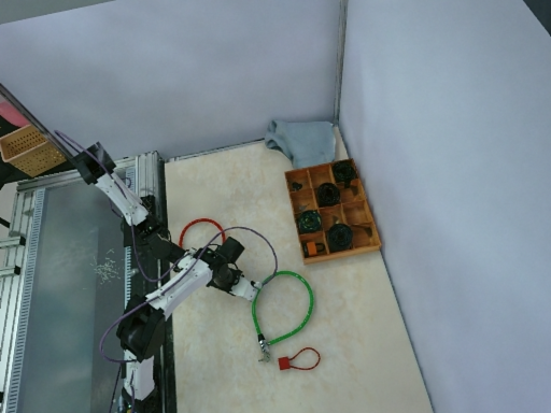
Distance of the dark rolled strip near <340, 168> from the lens in m?
1.36 meters
Distance of the blue grey cloth near <299, 138> from the lens in m?
1.47 meters
Distance of the wooden compartment box near <367, 233> from the lens in m?
1.29 meters
Distance of the black rolled strip near <341, 231> from the lens in m?
1.23 meters
Distance of point <369, 285> from the lens in m?
1.22 meters
Distance of point <381, 196> from the lens in m?
1.16 meters
Please estimate how far the blue grey cloth near <299, 138> lies from the dark rolled strip near <340, 168>. Measure in m.
0.22 meters
